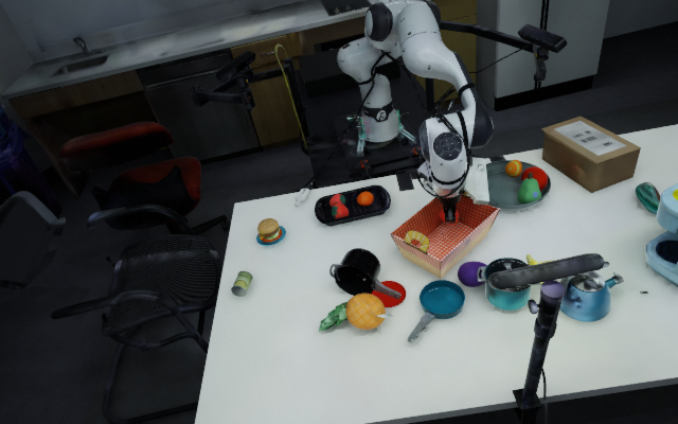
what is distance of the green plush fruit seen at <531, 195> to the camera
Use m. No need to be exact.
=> Close to 1.4 meters.
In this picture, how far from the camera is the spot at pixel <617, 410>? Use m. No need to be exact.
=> 1.7 meters from the camera.
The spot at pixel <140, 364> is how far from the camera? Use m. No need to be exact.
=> It's about 2.2 meters away.
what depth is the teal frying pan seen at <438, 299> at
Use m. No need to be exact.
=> Close to 1.2 meters.
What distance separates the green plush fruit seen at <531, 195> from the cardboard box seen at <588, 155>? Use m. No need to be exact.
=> 0.2 meters
